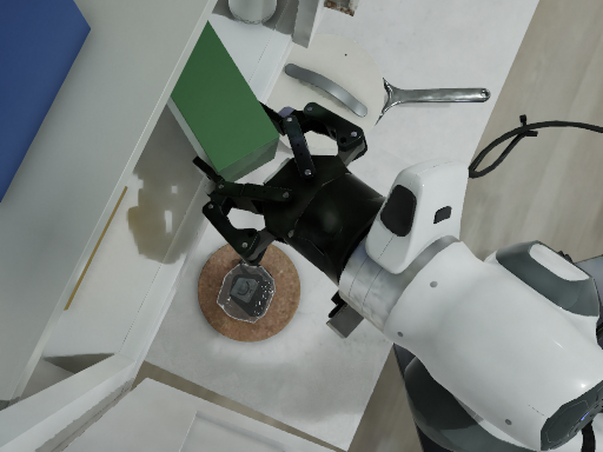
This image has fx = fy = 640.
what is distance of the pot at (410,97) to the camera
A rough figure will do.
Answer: 44 inches
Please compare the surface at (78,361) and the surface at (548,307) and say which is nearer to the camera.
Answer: the surface at (548,307)
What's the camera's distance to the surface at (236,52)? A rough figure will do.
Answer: 25 inches
